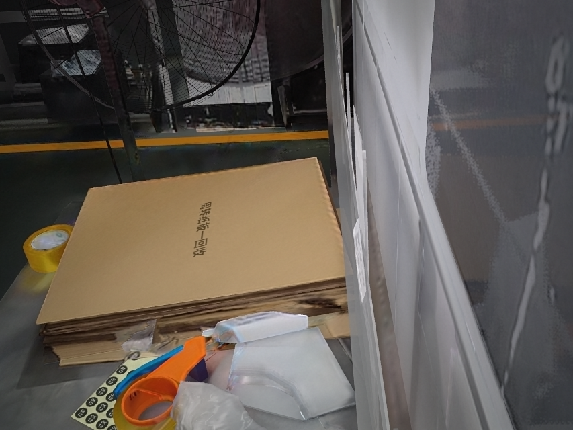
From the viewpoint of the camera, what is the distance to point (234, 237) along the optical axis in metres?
1.09

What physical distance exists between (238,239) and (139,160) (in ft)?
2.61

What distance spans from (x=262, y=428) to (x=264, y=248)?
1.268 ft

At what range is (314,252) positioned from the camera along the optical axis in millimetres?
1029

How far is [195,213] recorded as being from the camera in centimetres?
117.6

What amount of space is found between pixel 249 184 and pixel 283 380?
0.53 meters

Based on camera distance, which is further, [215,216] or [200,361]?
[215,216]

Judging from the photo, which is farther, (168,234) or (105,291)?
(168,234)

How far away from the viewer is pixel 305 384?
85.4cm

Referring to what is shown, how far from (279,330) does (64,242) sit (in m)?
0.54

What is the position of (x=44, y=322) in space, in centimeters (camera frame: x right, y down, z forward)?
(-40.9, 18.2, 92.5)

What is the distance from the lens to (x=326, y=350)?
907 mm

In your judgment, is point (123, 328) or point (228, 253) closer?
point (123, 328)

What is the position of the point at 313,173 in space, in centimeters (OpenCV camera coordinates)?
(6.3, -9.7, 128.3)

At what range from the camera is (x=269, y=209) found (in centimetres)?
116.7

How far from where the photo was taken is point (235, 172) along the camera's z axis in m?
1.32

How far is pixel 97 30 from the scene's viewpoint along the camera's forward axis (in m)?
1.51
